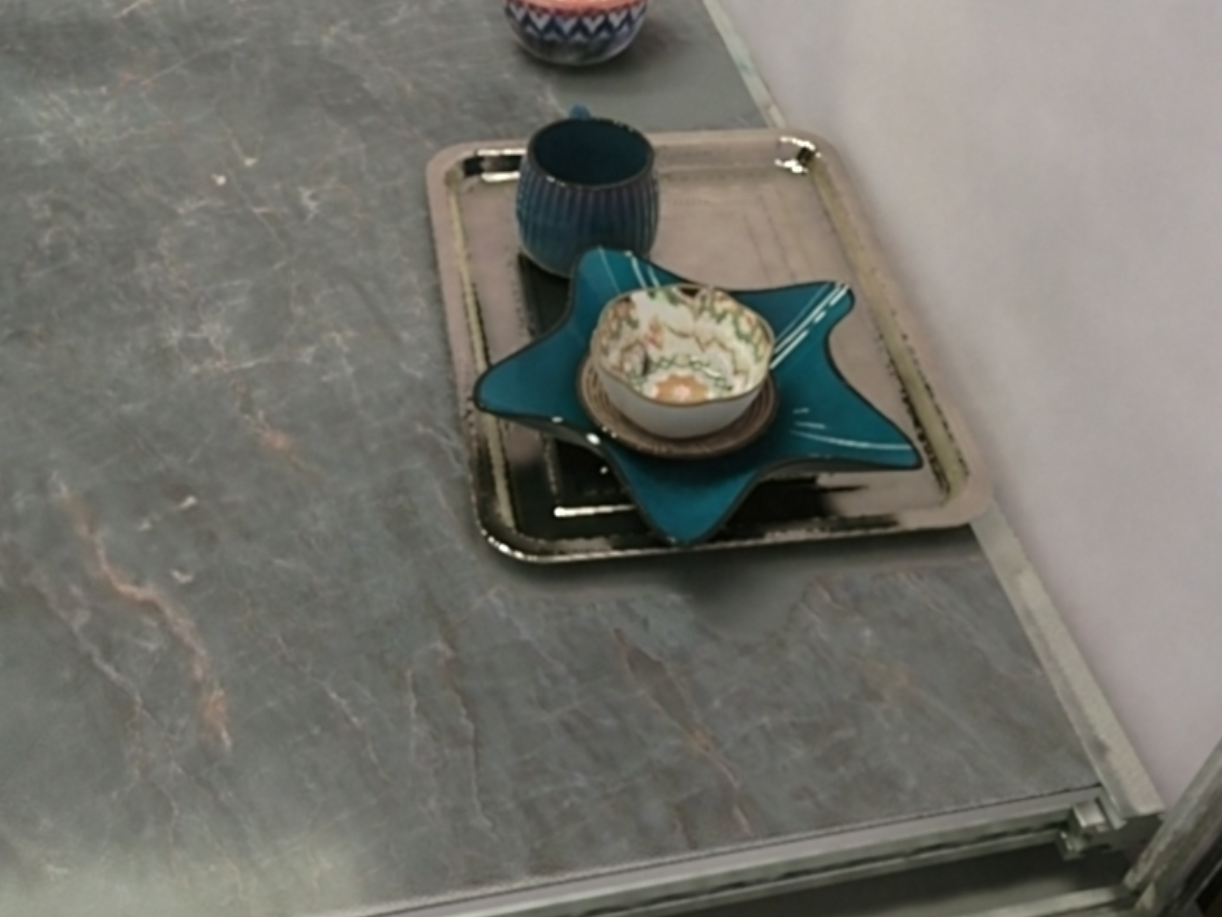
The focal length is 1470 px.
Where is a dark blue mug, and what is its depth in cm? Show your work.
Pixel: (573, 206)
Opposite edges: (515, 190), (659, 190)
Size in the image = 659 - 515 = 144 px
True size ≈ 8.0 cm
Depth = focal length · true size / size in the image = 1470 · 8.0 / 144 = 81.7 cm
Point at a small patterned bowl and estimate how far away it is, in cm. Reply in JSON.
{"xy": [645, 361], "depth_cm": 76.2}
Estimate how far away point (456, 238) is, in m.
0.842
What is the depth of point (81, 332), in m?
0.793
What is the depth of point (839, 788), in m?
0.625
